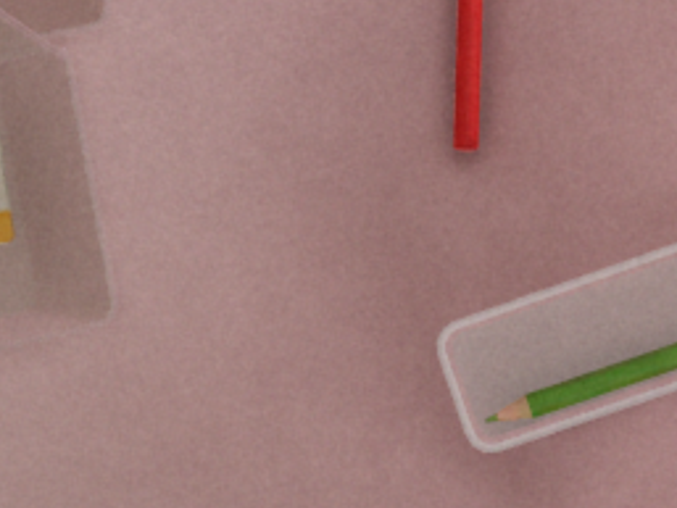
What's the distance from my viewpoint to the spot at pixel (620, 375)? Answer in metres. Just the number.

0.245

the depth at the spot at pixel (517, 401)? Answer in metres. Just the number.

0.252

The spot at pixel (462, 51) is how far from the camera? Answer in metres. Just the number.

0.270

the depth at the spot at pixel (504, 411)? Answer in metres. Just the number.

0.252

